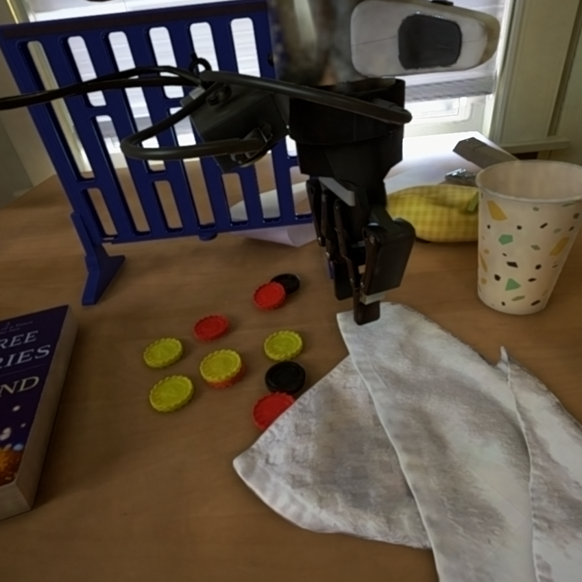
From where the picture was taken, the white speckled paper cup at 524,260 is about 30.8 centimetres away.
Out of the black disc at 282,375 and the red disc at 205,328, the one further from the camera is the red disc.
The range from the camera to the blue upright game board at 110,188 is 41.4 centimetres.
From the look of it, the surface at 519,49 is 76.6 centimetres from the camera.
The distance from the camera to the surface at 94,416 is 30.8 centimetres.
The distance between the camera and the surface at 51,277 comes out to 50.3 centimetres.
